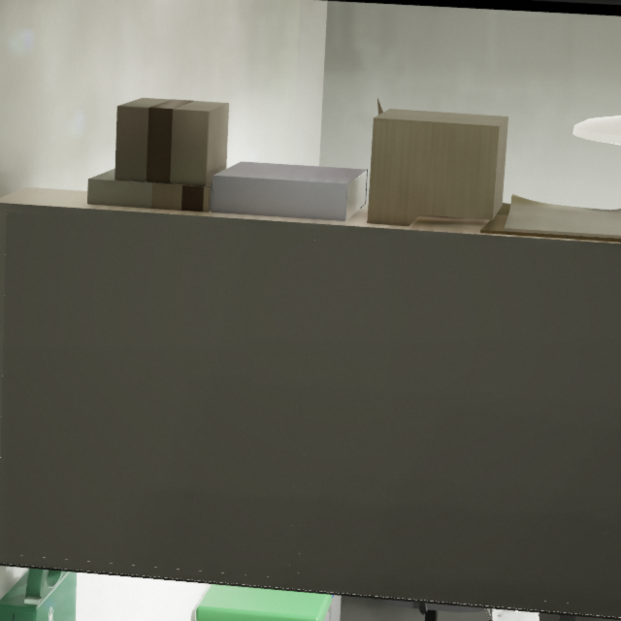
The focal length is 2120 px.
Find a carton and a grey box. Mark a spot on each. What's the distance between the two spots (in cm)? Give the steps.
Carton: pixel (446, 170), depth ~ 398.3 cm
Grey box: pixel (258, 189), depth ~ 405.0 cm
Offset across the image ~ 35.7 cm
Depth offset = 405.0 - 398.3 = 6.7 cm
Total distance = sqrt(offset across the image**2 + depth offset**2) = sqrt(35.7**2 + 6.7**2) = 36.3 cm
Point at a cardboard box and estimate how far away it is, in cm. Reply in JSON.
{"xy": [147, 192], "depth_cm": 408.1}
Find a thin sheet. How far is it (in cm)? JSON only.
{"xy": [577, 219], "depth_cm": 413.7}
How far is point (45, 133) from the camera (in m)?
4.452
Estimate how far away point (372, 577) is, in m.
4.097
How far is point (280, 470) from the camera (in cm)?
408.5
